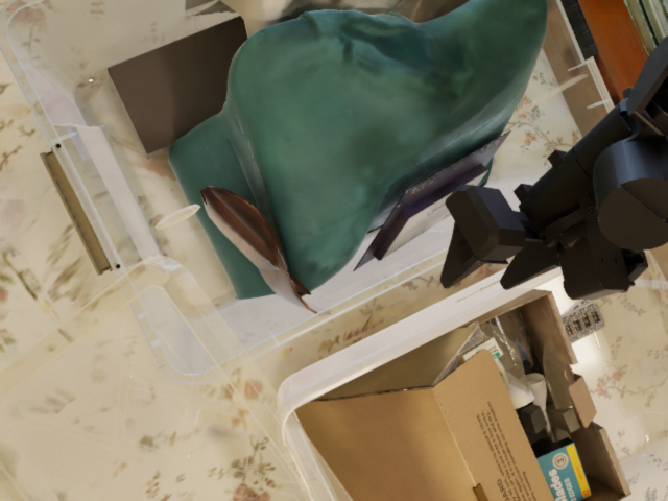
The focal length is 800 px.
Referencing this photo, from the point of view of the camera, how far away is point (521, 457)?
0.85m

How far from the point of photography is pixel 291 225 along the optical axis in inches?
31.32

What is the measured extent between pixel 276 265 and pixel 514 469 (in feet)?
1.08

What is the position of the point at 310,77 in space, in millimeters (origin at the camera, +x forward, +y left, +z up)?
(735, 22, 159)

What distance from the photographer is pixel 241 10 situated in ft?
2.59

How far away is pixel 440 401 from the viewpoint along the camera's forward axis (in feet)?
2.61

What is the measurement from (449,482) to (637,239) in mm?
377

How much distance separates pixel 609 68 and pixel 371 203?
44.2 centimetres

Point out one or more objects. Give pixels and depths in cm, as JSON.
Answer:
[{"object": "razor cartridge tray", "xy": [577, 323], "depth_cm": 109.0}, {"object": "dark flat package", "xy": [399, 229], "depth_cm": 85.3}, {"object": "brown curled wrapper", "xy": [260, 237], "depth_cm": 81.5}]

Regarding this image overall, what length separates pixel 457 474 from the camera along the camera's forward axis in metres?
0.81

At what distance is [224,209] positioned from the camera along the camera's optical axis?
781 millimetres

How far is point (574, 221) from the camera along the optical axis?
0.62 metres

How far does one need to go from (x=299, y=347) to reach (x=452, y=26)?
1.473 feet

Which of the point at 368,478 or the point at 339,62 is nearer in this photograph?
the point at 339,62

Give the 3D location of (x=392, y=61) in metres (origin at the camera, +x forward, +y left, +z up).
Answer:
(0.754, -0.056, 0.179)

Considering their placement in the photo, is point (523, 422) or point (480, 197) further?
point (523, 422)

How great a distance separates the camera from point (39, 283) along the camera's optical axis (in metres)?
0.95

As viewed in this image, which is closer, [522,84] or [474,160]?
[522,84]
